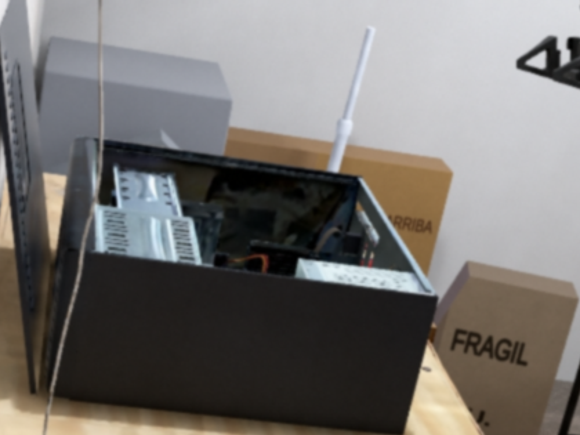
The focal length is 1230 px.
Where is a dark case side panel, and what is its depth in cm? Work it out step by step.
Position in the image: (10, 42)
Opposite edges: (8, 5), (41, 350)
Span in pixels = √((41 − 8)² + (350 − 5)²) = 347 px
True span ≈ 39.8 cm
Depth = focal length × true span / span in pixels = 1230 × 39.8 / 347 = 141.1 cm
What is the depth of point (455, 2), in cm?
360.9
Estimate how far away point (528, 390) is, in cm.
348.9
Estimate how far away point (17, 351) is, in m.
1.422
